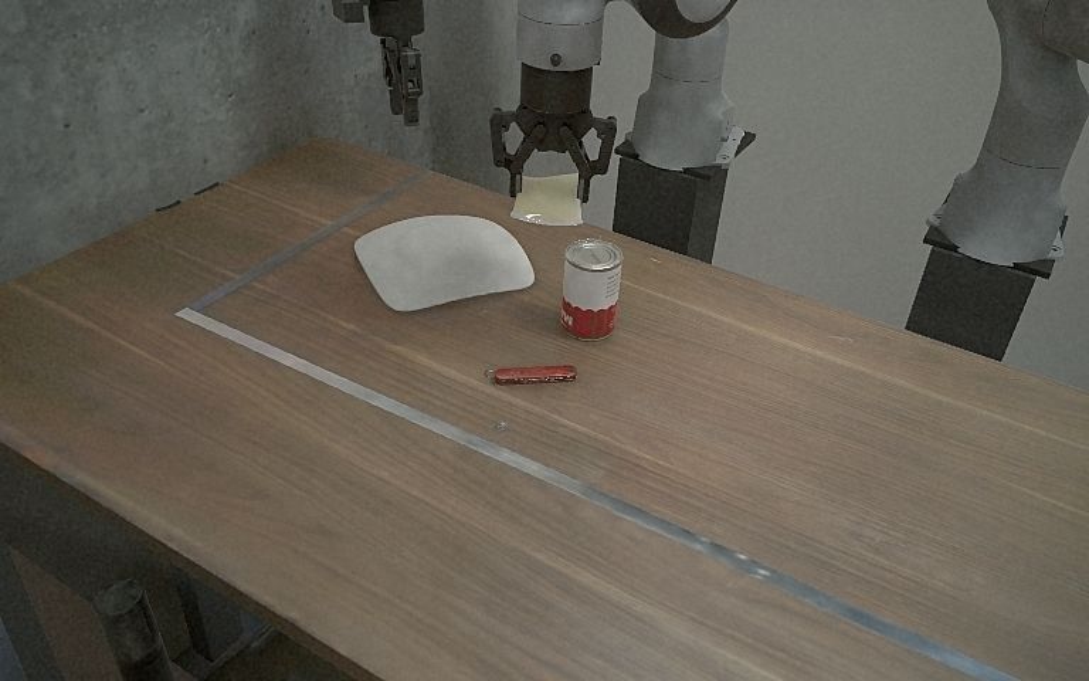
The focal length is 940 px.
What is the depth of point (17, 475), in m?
1.267
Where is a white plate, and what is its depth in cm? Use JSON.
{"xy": [445, 254], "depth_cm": 119.5}
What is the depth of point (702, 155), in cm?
148.8
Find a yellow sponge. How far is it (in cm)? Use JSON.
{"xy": [539, 193], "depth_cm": 106.2}
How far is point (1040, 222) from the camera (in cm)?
127.1
